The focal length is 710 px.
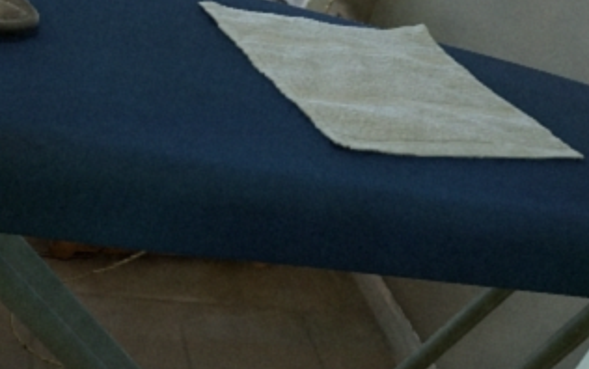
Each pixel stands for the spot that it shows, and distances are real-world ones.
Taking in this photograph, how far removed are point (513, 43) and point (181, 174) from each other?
131.8 cm

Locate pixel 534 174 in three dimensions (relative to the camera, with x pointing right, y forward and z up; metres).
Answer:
(0.163, 0.480, 0.008)

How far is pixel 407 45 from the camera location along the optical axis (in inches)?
25.45

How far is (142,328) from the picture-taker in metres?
1.589

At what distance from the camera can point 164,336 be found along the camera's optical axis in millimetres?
1591

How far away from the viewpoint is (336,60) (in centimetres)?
54.2

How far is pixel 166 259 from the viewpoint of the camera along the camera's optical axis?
1839 mm

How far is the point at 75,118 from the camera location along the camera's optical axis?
35.0 centimetres

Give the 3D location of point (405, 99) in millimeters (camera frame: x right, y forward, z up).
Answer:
(82, 516, 63)

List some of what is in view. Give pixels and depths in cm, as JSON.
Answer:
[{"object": "white towel", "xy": [416, 81], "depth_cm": 56.6}]

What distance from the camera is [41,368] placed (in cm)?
140.5

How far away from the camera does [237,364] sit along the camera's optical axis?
5.205 feet

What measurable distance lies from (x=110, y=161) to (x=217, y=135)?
68mm
